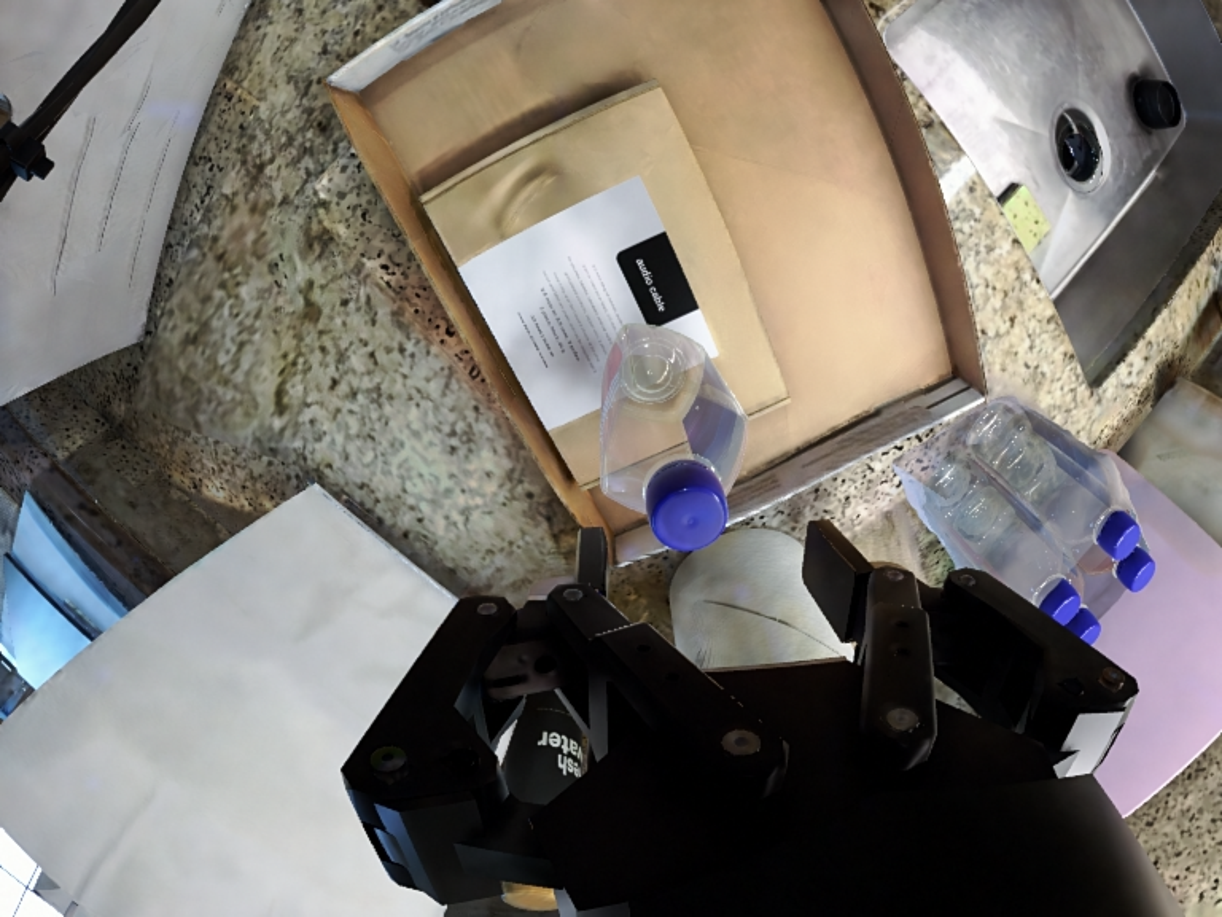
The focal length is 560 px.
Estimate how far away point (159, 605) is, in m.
0.228
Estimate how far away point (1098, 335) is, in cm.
42.5
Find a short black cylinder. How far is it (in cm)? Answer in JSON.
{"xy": [1141, 112], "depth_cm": 37.3}
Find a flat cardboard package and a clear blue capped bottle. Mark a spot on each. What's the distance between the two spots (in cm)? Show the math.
Flat cardboard package: at (629, 249), depth: about 32.6 cm
Clear blue capped bottle: at (670, 387), depth: about 23.5 cm
Difference in the image plane: about 9.9 cm
Depth difference = 32.6 - 23.5 = 9.1 cm
Straight-line distance = sqrt(difference in the image plane^2 + depth difference^2) = sqrt(9.9^2 + 9.1^2) = 13.4 cm
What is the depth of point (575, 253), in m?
0.326
